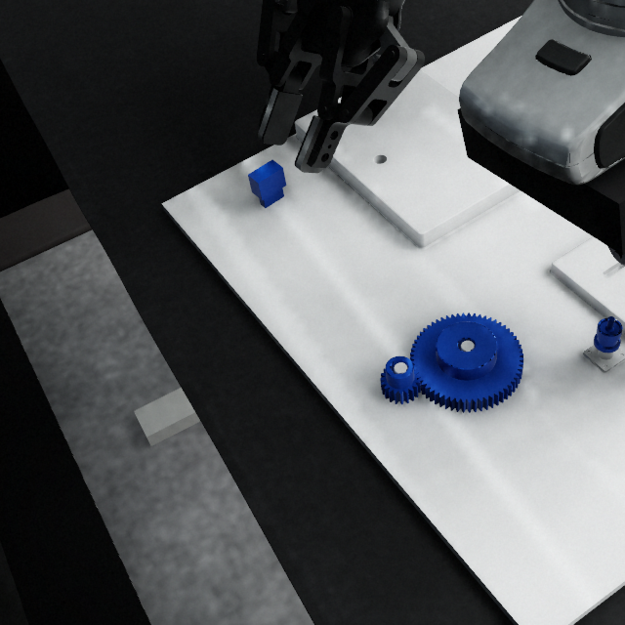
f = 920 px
Query: What's the spatial distance between the small blue gear located at (399,390) and the large blue gear located at (456,379)?
a: 32 mm
b: 16 mm
c: 63 mm
d: 126 mm
Result: a
Query: Width across the large blue gear located at (456,379), please.
a: 59 mm
b: 29 mm
Result: a
Query: For a two-finger grasp, how wide is the small blue gear located at (399,390) (mm)?
Result: 22 mm.
